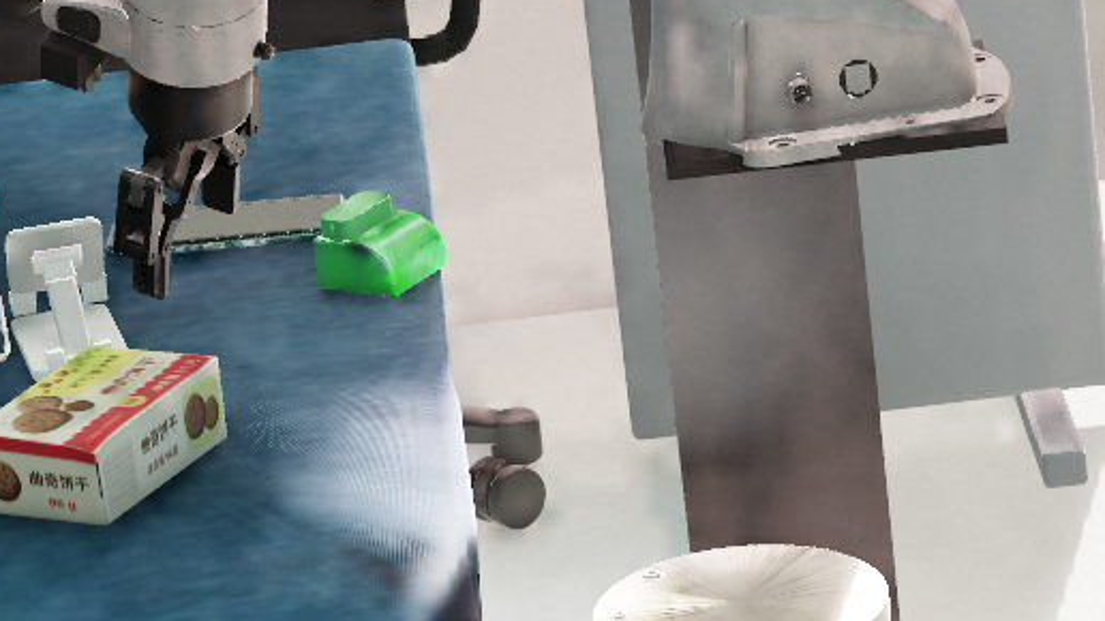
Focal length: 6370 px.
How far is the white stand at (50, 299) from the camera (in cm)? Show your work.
Real size ≈ 6.5 cm
Edges: (11, 308), (106, 287)
Size in pixels = √((106 - 11)² + (308 - 287)²) = 97 px
Depth = focal length × real size / size in pixels = 6370 × 6.5 / 97 = 426.9 cm
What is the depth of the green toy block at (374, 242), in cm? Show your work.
Real size ≈ 8.8 cm
Edges: (317, 236), (445, 251)
Size in pixels = √((445 - 317)² + (251 - 236)²) = 129 px
Depth = focal length × real size / size in pixels = 6370 × 8.8 / 129 = 434.5 cm
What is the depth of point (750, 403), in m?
4.381
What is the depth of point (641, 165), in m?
5.815
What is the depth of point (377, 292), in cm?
423.3
